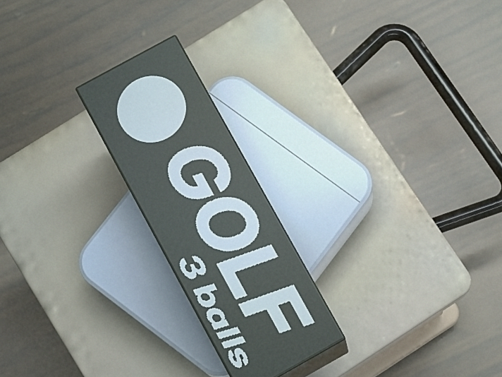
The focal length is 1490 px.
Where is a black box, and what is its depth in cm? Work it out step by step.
Position in the image: (173, 194)
Endpoints: (160, 249), (263, 191)
Span in pixels = sqrt((263 - 160)**2 + (249 - 191)**2) = 118 px
Real span ~ 4.2 cm
Depth = focal length * real span / span in pixels = 1490 * 4.2 / 118 = 53.0 cm
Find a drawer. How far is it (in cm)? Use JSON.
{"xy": [414, 47], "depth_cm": 68.3}
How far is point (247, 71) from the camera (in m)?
0.616
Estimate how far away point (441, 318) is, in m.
0.693
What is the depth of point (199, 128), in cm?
53.8
